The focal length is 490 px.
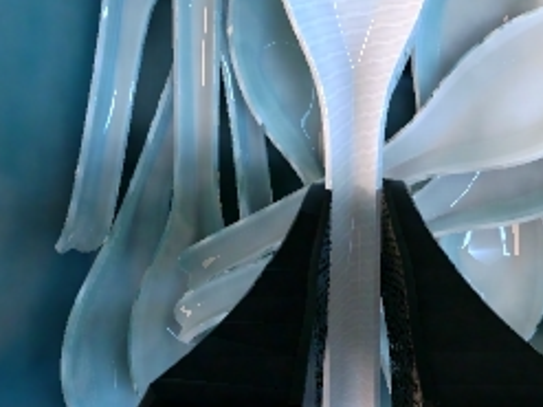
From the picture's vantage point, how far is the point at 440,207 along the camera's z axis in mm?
157

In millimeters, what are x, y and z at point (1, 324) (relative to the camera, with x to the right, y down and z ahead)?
(-79, 35, 170)

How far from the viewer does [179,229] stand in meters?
0.181

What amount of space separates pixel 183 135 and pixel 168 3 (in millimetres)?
49

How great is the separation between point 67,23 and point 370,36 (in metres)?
0.093

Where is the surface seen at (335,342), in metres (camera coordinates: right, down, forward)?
(0.017, 0.033, 0.125)

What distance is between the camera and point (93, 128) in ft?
0.529

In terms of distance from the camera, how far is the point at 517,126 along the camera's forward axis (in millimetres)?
140

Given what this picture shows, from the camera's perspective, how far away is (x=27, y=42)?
145mm

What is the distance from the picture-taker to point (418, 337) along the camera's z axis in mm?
76

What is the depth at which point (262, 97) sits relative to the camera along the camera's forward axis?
0.524ft

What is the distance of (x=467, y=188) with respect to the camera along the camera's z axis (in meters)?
0.155

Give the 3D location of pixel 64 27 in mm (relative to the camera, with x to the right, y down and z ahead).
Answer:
(-60, -54, 155)

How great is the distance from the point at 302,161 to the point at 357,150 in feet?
0.142

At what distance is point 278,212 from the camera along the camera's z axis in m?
0.162
